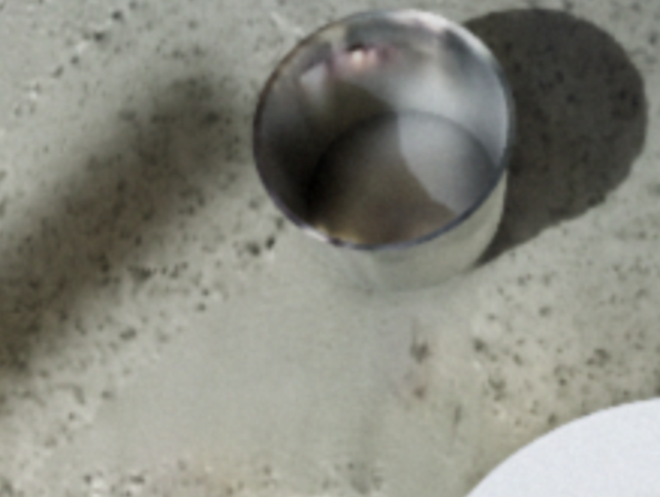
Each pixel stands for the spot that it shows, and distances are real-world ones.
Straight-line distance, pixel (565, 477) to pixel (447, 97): one hundred fifty-six millimetres.
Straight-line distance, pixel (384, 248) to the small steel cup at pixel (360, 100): one hundred four millimetres.
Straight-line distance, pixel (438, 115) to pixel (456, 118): nine millimetres.
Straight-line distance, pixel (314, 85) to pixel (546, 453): one hundred sixty-five millimetres.
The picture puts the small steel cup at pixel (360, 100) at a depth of five hundred ninety-eight millimetres.
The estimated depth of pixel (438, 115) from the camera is six hundred nine millimetres.
